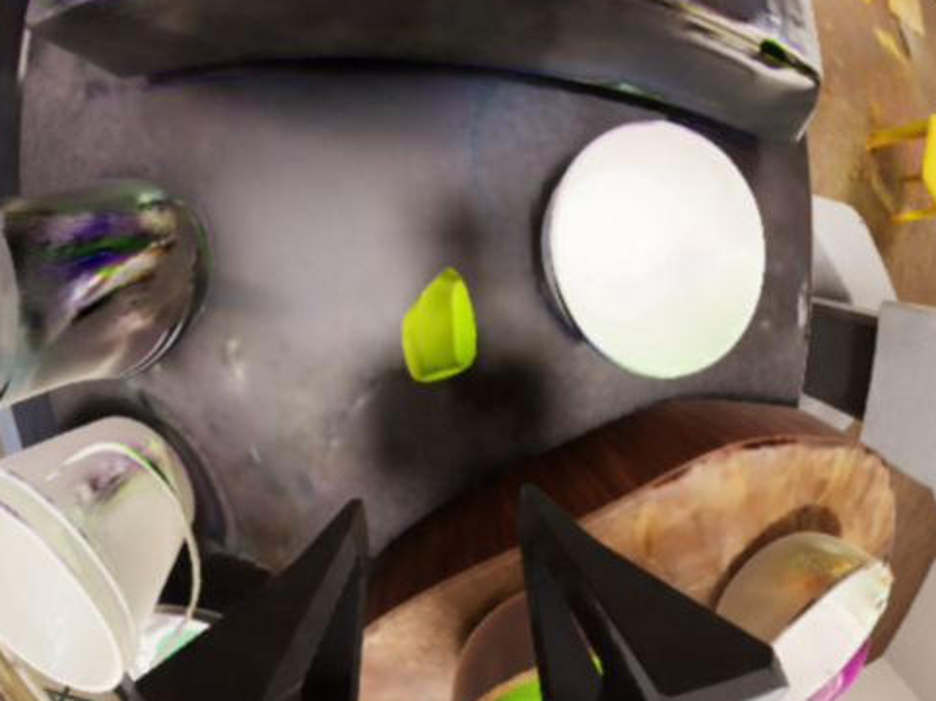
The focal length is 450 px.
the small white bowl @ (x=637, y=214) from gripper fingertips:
191 millimeters
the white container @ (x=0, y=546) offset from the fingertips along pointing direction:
22 millimeters
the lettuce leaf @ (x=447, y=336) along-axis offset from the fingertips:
129 millimeters
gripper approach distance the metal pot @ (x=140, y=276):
71 millimeters
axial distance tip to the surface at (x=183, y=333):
119 millimeters
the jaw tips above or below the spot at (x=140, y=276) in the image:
below
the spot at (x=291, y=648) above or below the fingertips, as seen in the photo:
below
